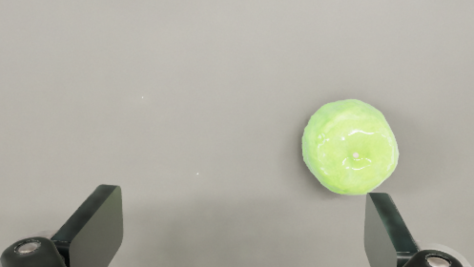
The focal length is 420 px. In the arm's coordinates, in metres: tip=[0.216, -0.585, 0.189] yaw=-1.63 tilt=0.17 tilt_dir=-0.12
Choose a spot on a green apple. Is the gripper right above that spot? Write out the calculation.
Green apple: pixel (340, 142)
Going straight down, the gripper lands at: (262, 126)
Offset right in the picture: about 0.060 m
Offset up in the picture: about -0.002 m
Picture right, in the arm's axes = (cos(yaw), sin(yaw)) = (cos(-1.63), sin(-1.63)) = (-0.059, -0.998)
Picture up, in the arm's axes = (-sin(yaw), cos(yaw)) = (0.998, -0.059)
Move = offset right * picture right + offset up * picture up = 0.060 * (-0.059, -0.998) + (-0.002) * (0.998, -0.059) = (-0.006, -0.060) m
New position = tip + move = (0.216, -0.585) + (-0.006, -0.060) = (0.210, -0.645) m
Distance to move = sqrt((-0.006)^2 + (-0.060)^2) = 0.060 m
Lined up (within 0.02 m)? 0.060 >= 0.02, so no
